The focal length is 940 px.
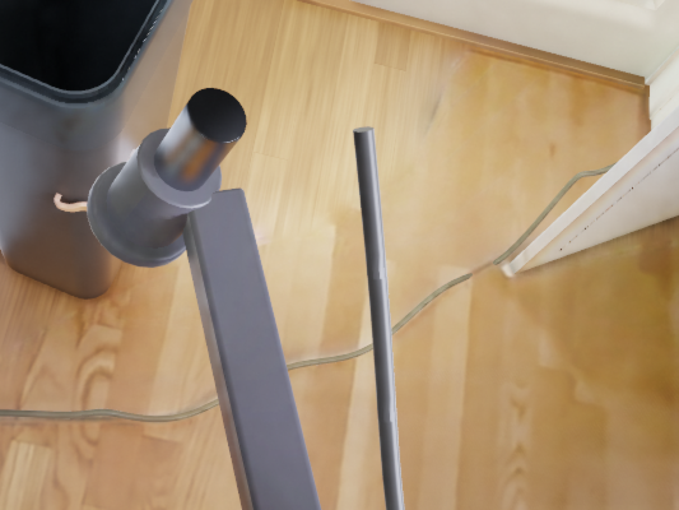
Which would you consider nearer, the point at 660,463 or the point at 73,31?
the point at 73,31

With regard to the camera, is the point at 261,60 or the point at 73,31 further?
the point at 261,60

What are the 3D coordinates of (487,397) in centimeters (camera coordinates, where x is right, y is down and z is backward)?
(22.4, 21.5, -142.7)

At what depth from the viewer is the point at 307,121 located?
1531 millimetres

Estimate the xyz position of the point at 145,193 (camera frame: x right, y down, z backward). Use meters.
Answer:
(-0.056, -0.018, -0.267)

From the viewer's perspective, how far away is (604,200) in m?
1.279

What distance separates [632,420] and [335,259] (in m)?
0.524

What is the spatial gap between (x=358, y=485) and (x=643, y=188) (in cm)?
57.4

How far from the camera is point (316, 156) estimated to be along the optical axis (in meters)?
1.512

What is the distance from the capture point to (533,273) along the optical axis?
1.523 meters

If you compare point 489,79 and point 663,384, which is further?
point 489,79

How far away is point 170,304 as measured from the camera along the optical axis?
1.367 meters

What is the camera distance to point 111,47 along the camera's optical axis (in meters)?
1.146

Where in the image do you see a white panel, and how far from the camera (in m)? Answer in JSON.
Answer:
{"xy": [668, 170], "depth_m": 1.255}

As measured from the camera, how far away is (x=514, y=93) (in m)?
1.645

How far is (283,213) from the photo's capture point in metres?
1.461

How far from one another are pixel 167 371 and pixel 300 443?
110.8cm

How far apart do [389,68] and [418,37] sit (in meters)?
0.089
